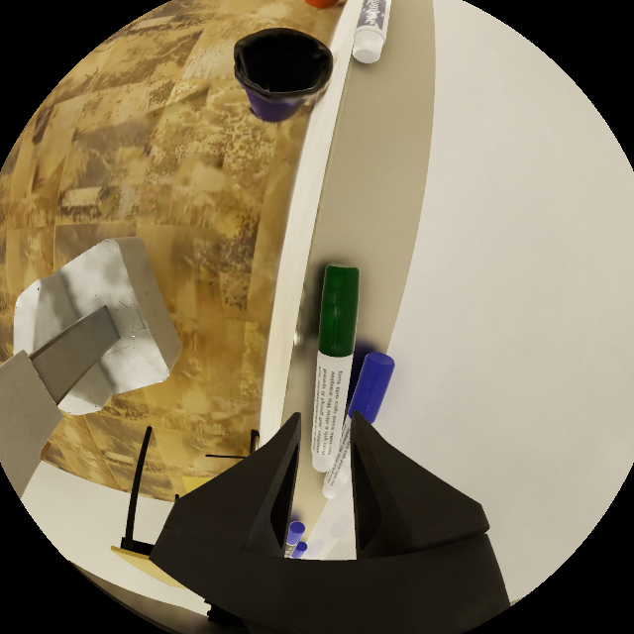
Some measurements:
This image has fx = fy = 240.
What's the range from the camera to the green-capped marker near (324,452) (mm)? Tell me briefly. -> Roughly 133 mm from the viewpoint.
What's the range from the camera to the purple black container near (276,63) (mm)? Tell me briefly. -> Roughly 509 mm from the viewpoint.
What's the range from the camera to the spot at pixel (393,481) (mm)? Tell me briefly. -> Roughly 47 mm from the viewpoint.
